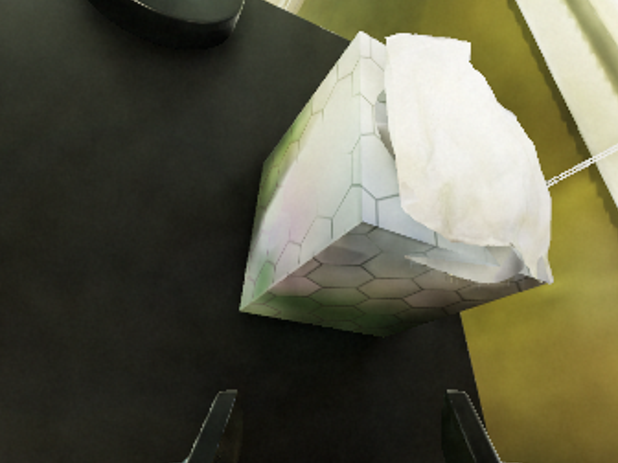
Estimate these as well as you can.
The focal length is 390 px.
depth at the point at (554,210)	37.8 cm
viewer distance to the crumpled tissue at pixel (449,146)	16.0 cm
the tissue box at pixel (326,265) or the point at (300,451) farther away	the point at (300,451)
